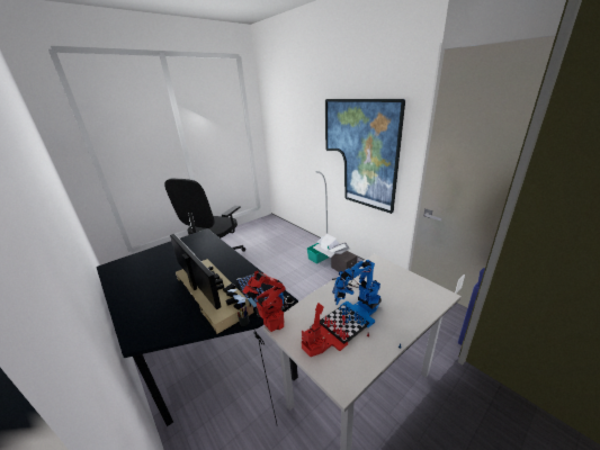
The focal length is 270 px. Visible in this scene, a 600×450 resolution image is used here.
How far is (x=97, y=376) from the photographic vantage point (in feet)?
2.56

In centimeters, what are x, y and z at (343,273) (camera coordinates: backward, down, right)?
(-131.2, 23.7, 21.4)

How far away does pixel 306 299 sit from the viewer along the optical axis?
5.256 feet

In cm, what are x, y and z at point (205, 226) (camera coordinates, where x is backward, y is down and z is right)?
(-291.5, 1.9, -99.2)

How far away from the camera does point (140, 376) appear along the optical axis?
6.721 feet

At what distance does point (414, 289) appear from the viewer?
1.62m

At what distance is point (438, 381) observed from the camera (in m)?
1.84

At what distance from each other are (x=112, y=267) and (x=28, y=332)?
6.156 feet

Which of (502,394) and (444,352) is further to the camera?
(444,352)

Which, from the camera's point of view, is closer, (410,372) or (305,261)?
(410,372)

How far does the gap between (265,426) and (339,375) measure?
2.849 feet

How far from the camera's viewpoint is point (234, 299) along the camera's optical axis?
1.53m

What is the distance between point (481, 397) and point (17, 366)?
7.437ft

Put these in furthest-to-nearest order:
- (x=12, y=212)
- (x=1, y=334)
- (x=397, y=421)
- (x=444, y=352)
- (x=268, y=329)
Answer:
(x=444, y=352)
(x=397, y=421)
(x=268, y=329)
(x=12, y=212)
(x=1, y=334)

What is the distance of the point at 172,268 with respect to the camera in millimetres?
2003

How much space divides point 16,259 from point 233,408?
66.45 inches

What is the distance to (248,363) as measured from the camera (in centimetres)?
207.6

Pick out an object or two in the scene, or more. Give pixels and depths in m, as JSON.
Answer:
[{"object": "monitor", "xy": [206, 278], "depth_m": 1.400}, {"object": "chess board", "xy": [355, 326], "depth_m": 1.375}, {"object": "stand", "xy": [224, 322], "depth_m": 1.438}]
